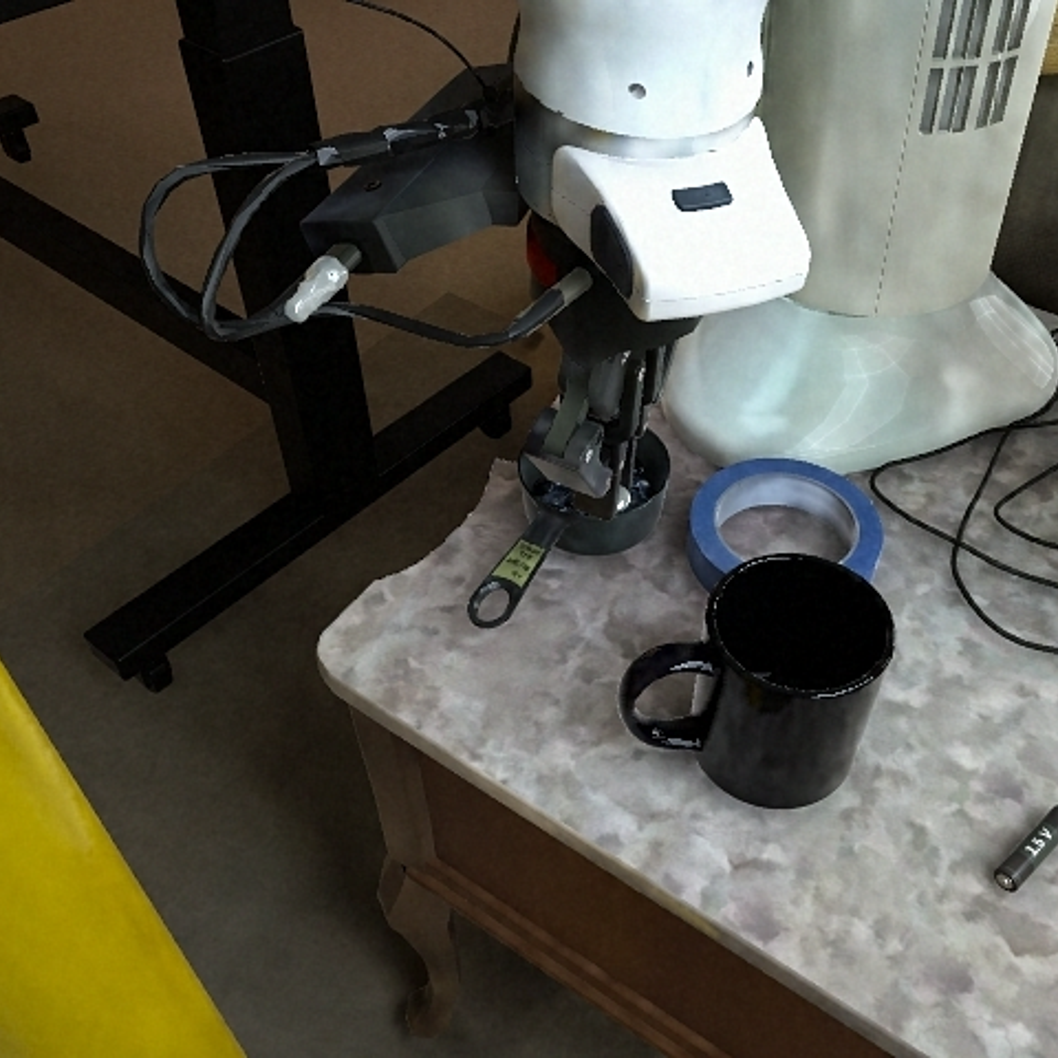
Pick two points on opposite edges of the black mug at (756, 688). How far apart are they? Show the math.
Actual span ≈ 11.7 cm
Opposite edges: (705, 774), (833, 561)
Span in the image = sqrt((833 - 705)^2 + (774 - 561)^2) = 249 px
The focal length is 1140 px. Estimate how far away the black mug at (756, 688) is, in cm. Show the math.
Distance = focal length * actual span / span in the image = 1140 * 11.7 / 249 = 53.6 cm
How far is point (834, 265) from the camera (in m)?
0.665
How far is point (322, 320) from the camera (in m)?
1.123
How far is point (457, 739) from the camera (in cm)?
55.6
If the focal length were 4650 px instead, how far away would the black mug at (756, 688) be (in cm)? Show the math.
Distance = focal length * actual span / span in the image = 4650 * 11.7 / 249 = 218.5 cm
